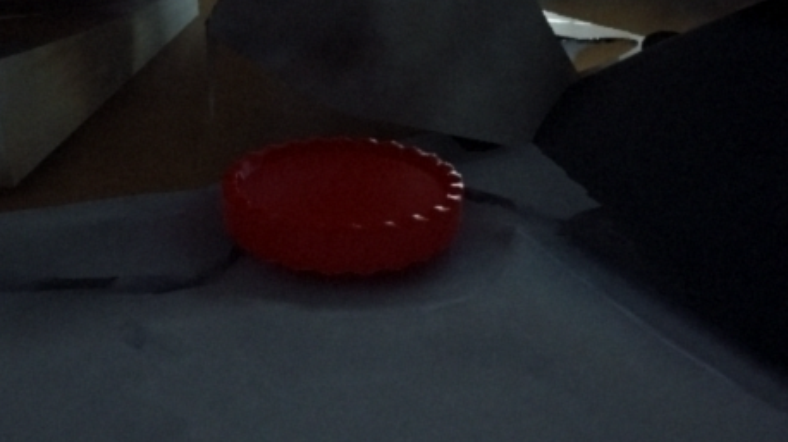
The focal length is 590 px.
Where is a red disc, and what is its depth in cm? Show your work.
Position in the image: (307, 188)
Edges: (224, 205), (462, 205)
Size in pixels = 462 - 224 = 238 px
Physical size ≈ 2.9 cm
Depth = focal length * physical size / size in pixels = 590 * 2.9 / 238 = 7.2 cm
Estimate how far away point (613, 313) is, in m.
0.06
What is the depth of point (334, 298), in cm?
6.4
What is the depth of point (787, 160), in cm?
8.2
